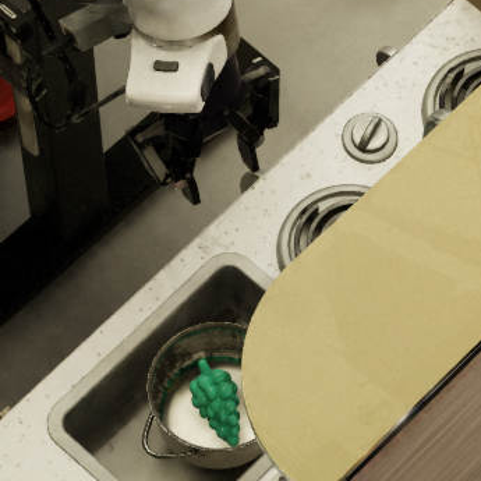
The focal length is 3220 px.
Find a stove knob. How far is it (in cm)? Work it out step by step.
Position in the image: (368, 131)
Edges: (370, 115), (370, 154)
Size in pixels = 154 - 115 = 39 px
True size ~ 3.9 cm
Depth = focal length * true size / size in pixels = 3220 * 3.9 / 39 = 322.0 cm
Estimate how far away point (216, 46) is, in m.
2.67
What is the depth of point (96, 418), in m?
2.97
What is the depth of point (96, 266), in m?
3.62
